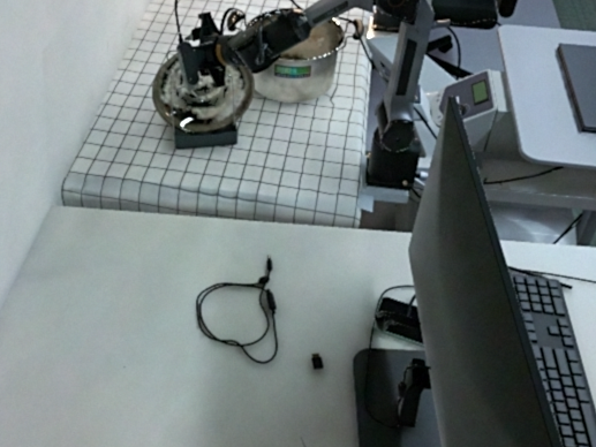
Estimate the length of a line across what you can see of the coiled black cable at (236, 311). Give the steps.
True size ≈ 13.4 cm
Edge pixels: (197, 315), (276, 308)
Size in the image = √((276 − 197)² + (315 − 308)²) = 79 px
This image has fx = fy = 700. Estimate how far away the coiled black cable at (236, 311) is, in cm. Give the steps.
Distance = focal length × true size ÷ size in the image = 700 × 13.4 ÷ 79 = 118.7 cm
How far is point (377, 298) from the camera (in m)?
1.20
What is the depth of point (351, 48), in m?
1.77
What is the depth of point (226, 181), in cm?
141.2
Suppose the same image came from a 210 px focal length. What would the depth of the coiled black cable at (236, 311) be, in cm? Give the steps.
Distance = focal length × true size ÷ size in the image = 210 × 13.4 ÷ 79 = 35.6 cm
